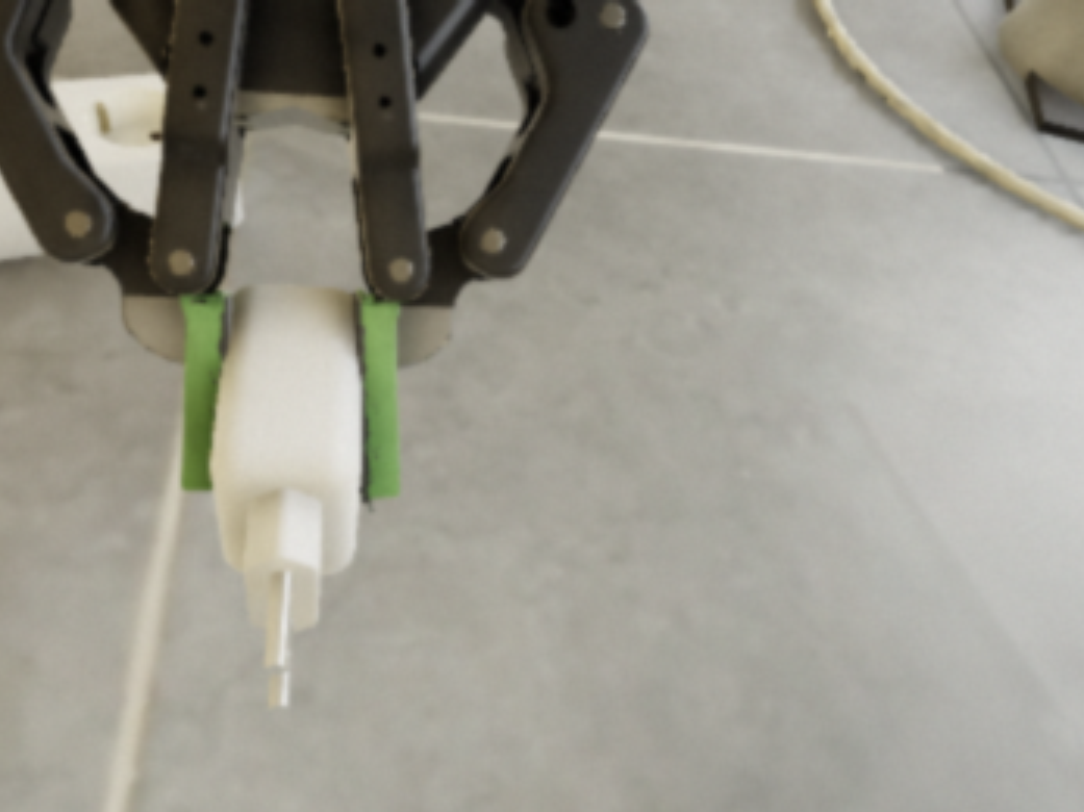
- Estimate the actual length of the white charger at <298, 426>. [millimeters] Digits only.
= 82
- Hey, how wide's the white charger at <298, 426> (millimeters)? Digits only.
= 26
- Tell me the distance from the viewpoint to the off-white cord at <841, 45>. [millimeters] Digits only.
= 508
